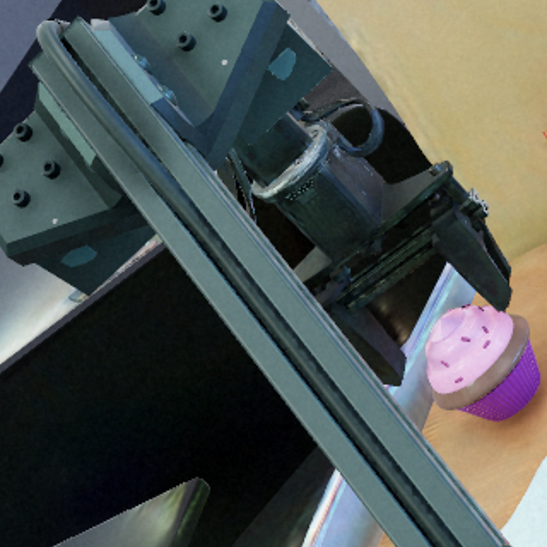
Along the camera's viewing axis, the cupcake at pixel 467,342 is 0.96 m out.
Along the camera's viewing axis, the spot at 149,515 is 1.42 m out.
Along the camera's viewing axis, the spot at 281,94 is 0.67 m out.
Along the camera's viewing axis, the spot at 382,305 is 1.78 m out.
